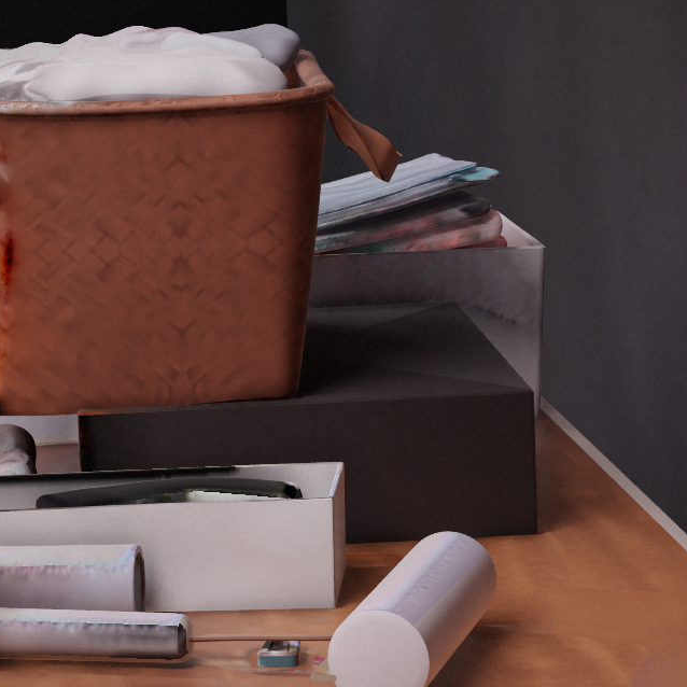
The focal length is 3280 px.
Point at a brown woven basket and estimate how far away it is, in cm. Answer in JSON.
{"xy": [54, 313], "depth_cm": 179.2}
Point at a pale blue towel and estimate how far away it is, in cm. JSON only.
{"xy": [365, 197], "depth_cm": 216.5}
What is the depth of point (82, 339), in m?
1.795
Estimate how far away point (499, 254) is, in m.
2.137
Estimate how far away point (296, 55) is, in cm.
195.2
